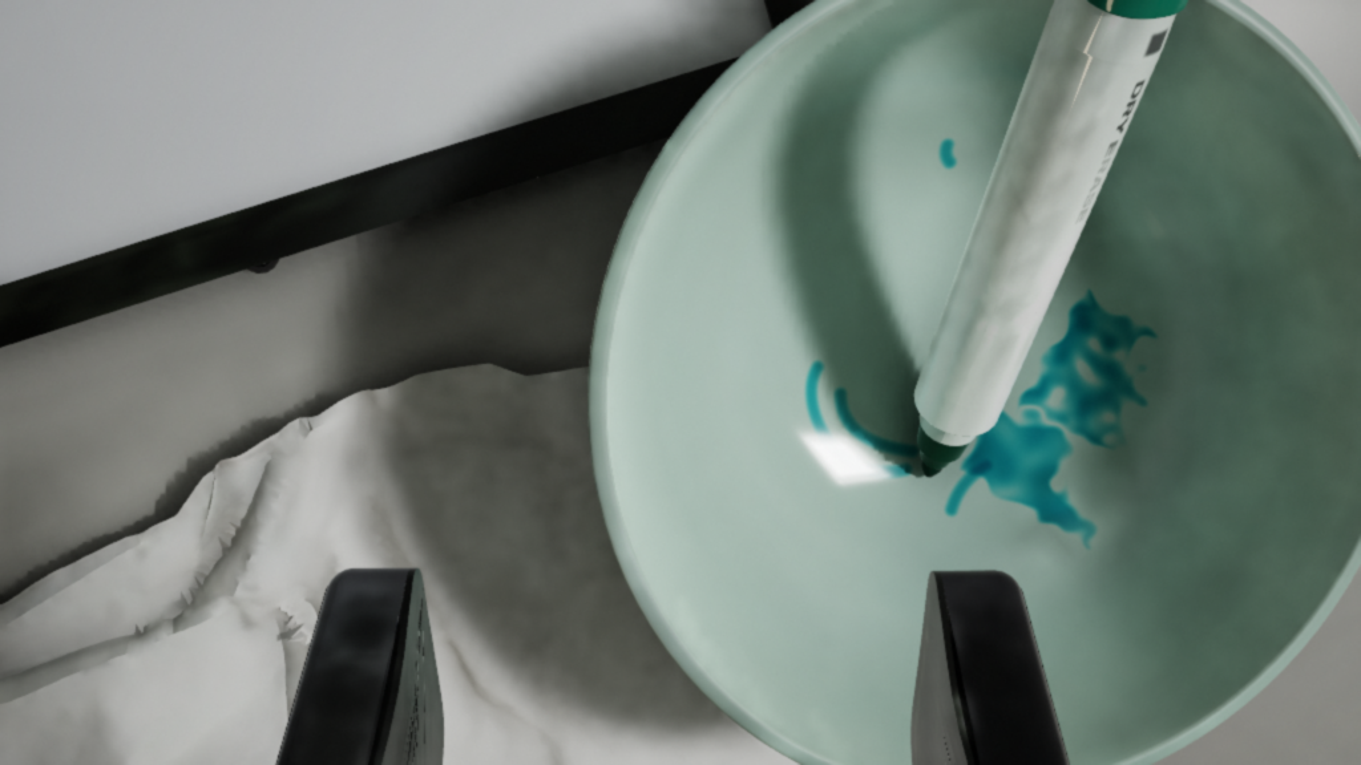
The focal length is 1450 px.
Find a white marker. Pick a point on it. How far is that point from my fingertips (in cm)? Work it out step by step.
Where the fingertips would meet: pixel (678, 627), depth ~ 12.3 cm
White marker: pixel (1045, 166), depth ~ 24.4 cm
Ahead = object depth - fingertip depth = 24.4 - 12.3 = 12.1 cm
Right of the fingertips ~ 6.1 cm
Down from the fingertips ~ -5.7 cm
Total distance = sqrt(ahead**2 + right**2 + down**2) = sqrt(12.1**2 + 6.1**2 + (-5.7)**2) = 14.7 cm
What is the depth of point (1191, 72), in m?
0.266
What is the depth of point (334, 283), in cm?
29.6
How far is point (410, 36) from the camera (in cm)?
27.6
